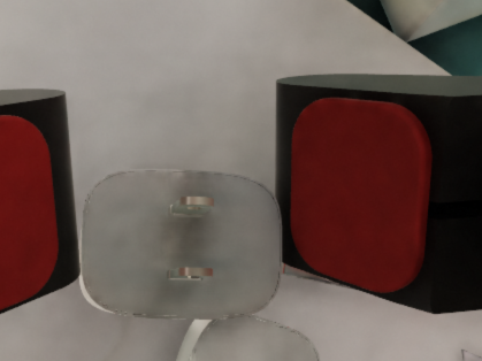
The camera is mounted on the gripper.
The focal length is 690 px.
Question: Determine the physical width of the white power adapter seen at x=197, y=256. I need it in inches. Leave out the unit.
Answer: 1.6

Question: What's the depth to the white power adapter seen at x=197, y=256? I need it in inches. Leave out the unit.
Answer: 5.5

